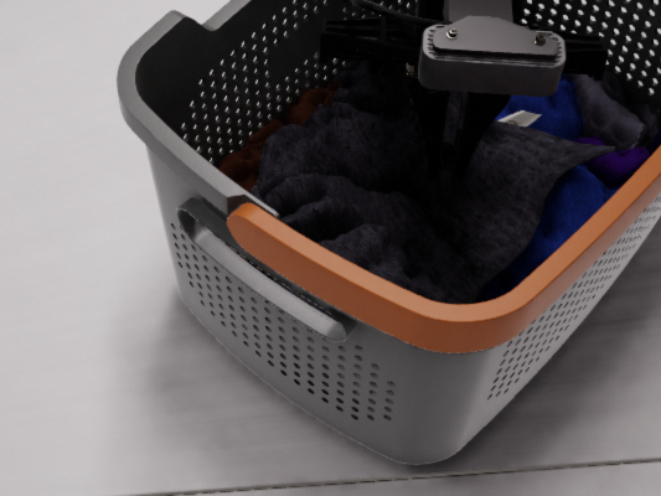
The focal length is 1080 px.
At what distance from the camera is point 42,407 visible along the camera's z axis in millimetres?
673

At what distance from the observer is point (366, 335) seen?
55.0cm

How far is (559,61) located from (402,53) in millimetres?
104

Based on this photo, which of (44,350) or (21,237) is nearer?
(44,350)

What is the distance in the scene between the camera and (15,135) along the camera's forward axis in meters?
0.80

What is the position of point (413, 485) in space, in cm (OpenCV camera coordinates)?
(5.0, 14.2, 64.9)

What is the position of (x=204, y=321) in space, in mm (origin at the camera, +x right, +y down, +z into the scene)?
(-82, 48, 695)

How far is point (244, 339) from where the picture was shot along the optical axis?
2.145 ft

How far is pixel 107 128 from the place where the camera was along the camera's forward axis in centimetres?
81.1

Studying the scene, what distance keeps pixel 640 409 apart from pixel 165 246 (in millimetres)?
332

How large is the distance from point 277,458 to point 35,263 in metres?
0.22

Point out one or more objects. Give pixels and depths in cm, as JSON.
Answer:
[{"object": "gray perforated plastic basket", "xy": [159, 87], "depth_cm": 60.9}]

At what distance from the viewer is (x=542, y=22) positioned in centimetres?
82.1

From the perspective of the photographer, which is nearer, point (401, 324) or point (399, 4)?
point (401, 324)

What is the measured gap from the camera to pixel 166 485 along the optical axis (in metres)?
0.64

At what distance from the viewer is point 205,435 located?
2.179ft

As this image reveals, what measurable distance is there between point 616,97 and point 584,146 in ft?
0.36
